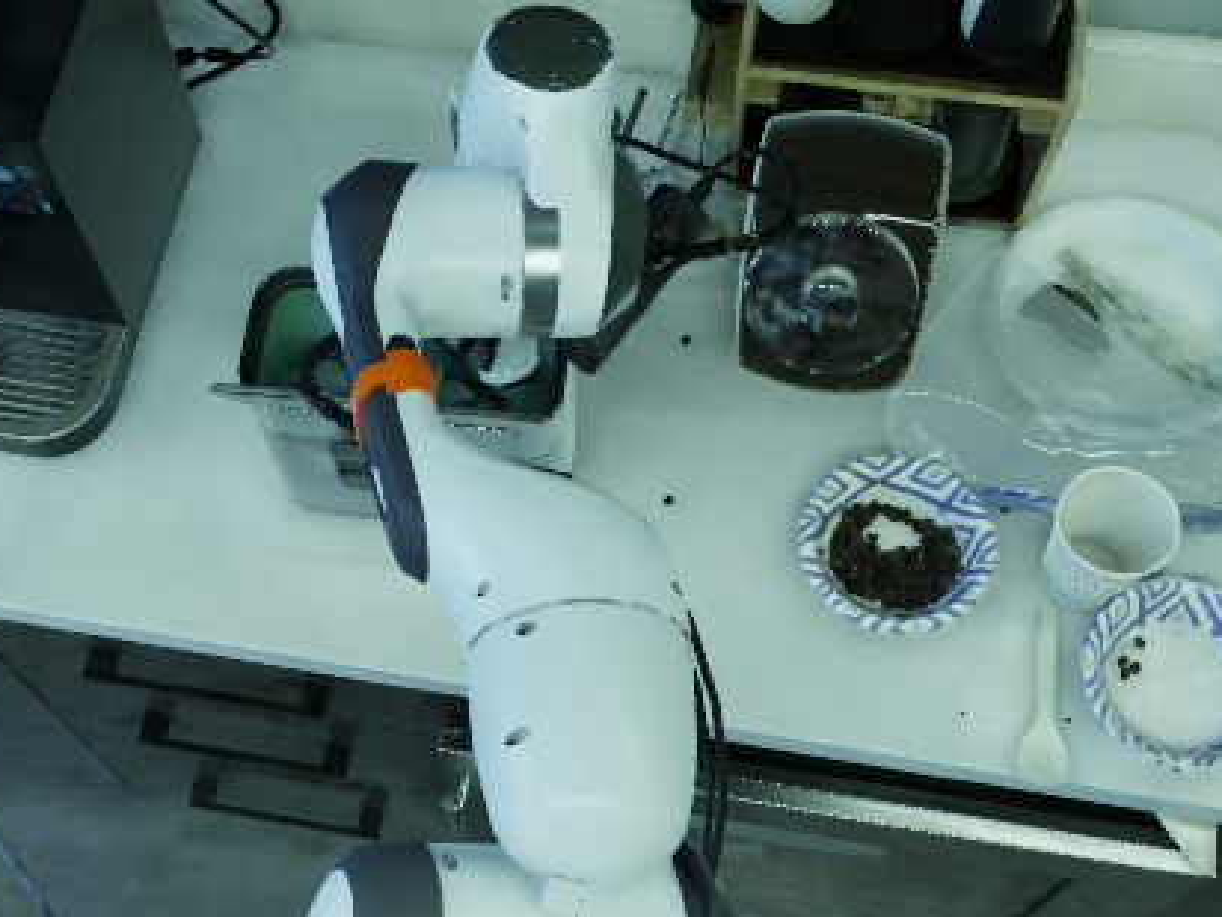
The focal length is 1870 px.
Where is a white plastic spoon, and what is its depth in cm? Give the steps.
Position in the image: (1042, 770)
Edges: (1042, 605), (1042, 786)
Apparent size = 786 − 605 = 181 px
Real size ≈ 14.4 cm
Depth = focal length × real size / apparent size = 1870 × 14.4 / 181 = 148.8 cm
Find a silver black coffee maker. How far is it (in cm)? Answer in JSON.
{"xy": [37, 176], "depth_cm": 139.6}
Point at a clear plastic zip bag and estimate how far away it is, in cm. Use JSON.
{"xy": [1012, 336], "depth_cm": 151.2}
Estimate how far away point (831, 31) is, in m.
1.471
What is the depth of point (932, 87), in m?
1.443
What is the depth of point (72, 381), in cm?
159.5
